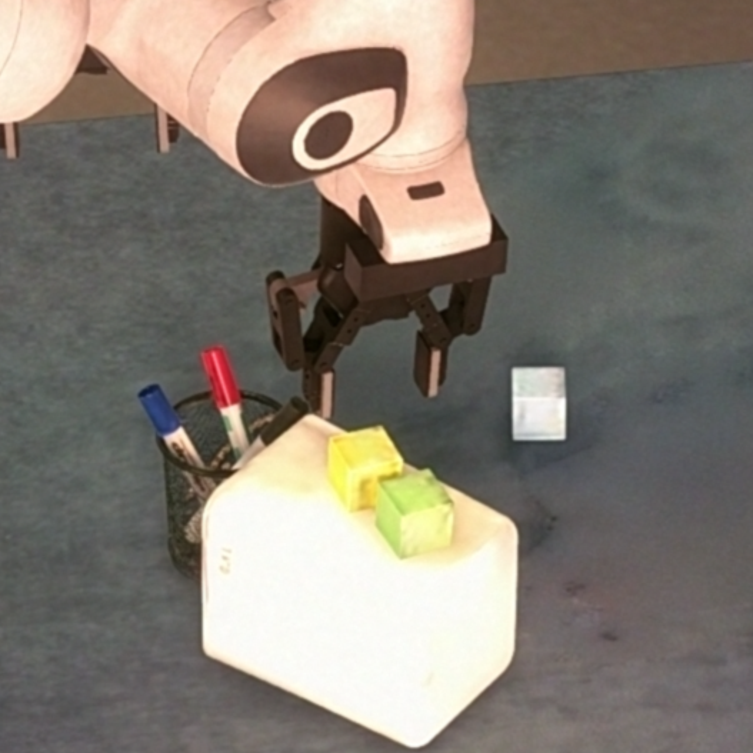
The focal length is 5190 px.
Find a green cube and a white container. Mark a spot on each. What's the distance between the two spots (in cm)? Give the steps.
Green cube: pixel (409, 529), depth ≈ 310.9 cm
White container: pixel (386, 657), depth ≈ 313.2 cm
Gap in the image plane ≈ 8.0 cm
Depth gap = 313.2 - 310.9 = 2.3 cm
Straight-line distance = sqrt(gap in the image plane^2 + depth gap^2) = sqrt(8.0^2 + 2.3^2) = 8.3 cm
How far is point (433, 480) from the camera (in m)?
3.13
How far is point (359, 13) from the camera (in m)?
2.88
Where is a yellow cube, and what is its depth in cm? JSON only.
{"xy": [352, 472], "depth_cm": 313.3}
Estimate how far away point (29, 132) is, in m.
3.72
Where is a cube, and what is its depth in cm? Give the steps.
Location: (539, 403)
Edges: (538, 367), (538, 440)
Span in the image = 440 - 367 = 73 px
Real span ≈ 4.8 cm
Distance = focal length * real span / span in the image = 5190 * 4.8 / 73 = 341.3 cm
